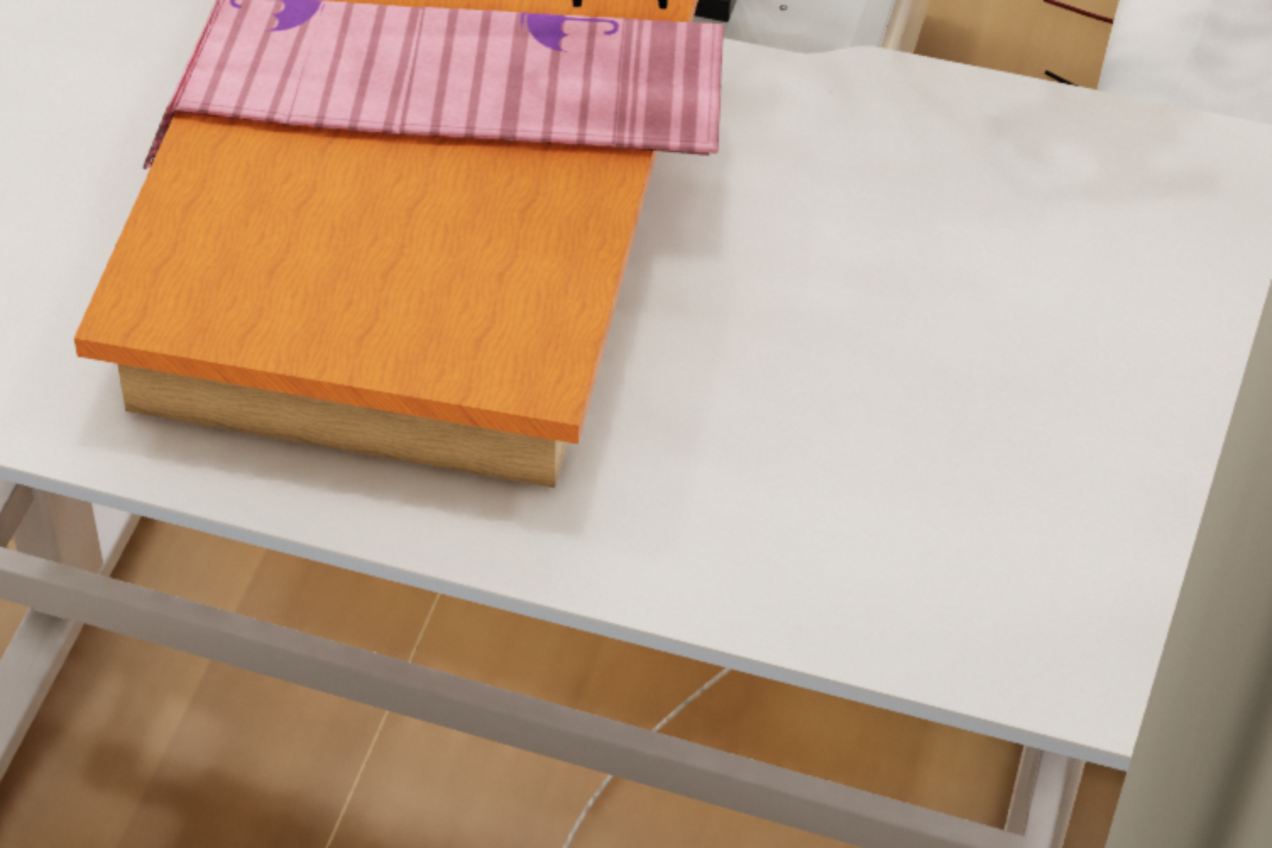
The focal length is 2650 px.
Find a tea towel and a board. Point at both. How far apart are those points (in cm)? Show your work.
Tea towel: at (259, 51), depth ≈ 203.8 cm
Board: at (366, 254), depth ≈ 189.8 cm
Offset across the image ≈ 17.6 cm
Depth offset = 203.8 − 189.8 = 14.0 cm
Straight-line distance = √(offset across the image² + depth offset²) = √(17.6² + 14.0²) = 22.5 cm
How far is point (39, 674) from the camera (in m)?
2.61
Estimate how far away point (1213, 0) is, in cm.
260.2
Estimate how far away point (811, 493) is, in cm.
185.8
